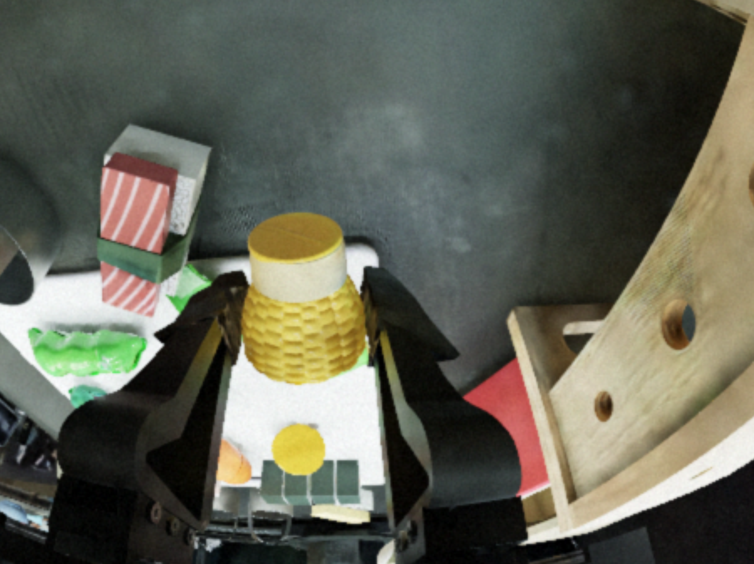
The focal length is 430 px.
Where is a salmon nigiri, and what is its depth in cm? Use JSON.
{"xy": [148, 261], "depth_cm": 15.1}
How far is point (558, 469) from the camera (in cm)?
15.3
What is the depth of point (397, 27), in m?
0.132
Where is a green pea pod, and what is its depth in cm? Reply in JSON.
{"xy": [104, 345], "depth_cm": 20.8}
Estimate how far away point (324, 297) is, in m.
0.111
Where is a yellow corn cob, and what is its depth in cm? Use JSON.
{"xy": [309, 332], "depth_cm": 11.1}
